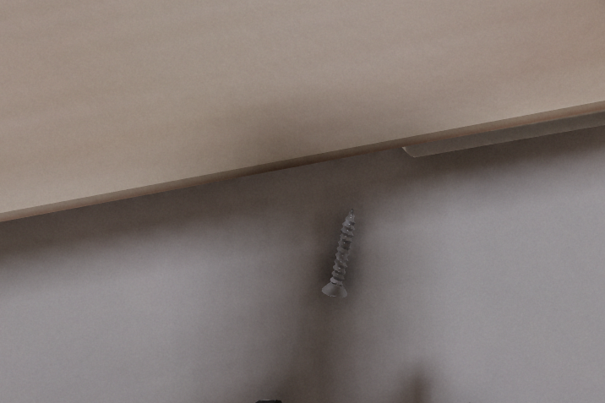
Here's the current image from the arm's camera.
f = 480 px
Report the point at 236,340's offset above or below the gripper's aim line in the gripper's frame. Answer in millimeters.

down 14

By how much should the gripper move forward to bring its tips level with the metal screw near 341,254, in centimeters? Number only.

3.8

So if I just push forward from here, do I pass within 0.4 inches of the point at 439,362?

No

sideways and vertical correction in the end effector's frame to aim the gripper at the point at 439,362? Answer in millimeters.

right 18, then down 19

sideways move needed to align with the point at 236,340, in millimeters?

left 36

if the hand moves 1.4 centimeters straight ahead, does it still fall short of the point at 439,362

Yes

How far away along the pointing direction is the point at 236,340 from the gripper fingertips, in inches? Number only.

1.3

